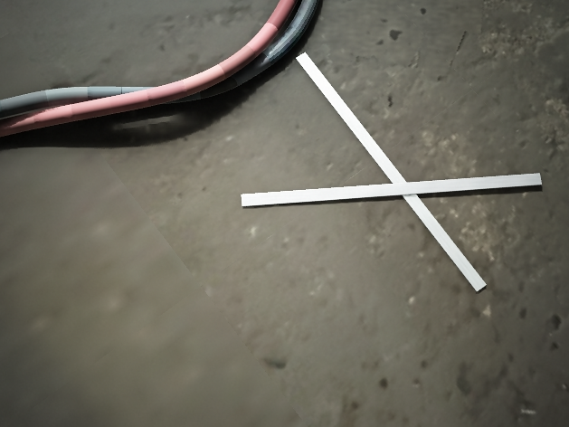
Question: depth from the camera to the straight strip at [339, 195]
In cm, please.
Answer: approximately 97.0 cm

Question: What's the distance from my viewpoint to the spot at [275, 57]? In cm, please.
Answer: approximately 100.6 cm

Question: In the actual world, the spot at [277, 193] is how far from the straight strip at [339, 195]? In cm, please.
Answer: approximately 7.1 cm

